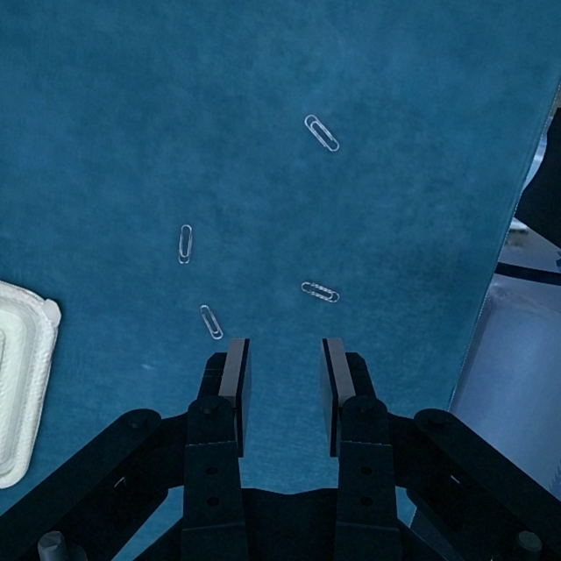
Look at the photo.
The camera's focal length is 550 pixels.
pixel (504, 173) distance from lens: 35.5 centimeters
sensor-to-pixel (401, 493) distance: 44.8 centimeters
pixel (259, 502) depth (from camera): 12.1 centimeters
